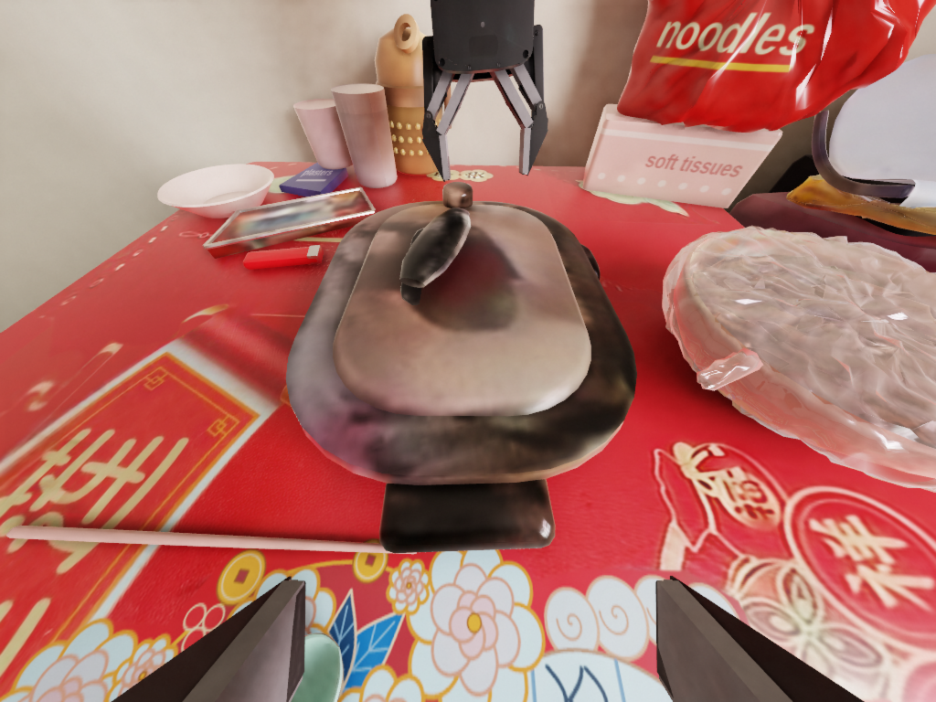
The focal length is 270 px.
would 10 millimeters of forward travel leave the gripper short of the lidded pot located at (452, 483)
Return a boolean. True
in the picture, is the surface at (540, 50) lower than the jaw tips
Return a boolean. False.
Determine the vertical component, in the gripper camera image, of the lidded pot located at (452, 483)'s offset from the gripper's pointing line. Moving 18 millimeters up aligns it.
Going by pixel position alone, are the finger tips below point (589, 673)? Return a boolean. False.
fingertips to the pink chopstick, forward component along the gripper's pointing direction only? It's 52 millimeters.
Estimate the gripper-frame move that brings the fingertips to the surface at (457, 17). The move is 12 millimeters to the left, 338 millimeters up and 100 millimeters forward.
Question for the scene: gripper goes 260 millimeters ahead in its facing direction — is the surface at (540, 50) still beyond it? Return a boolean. False
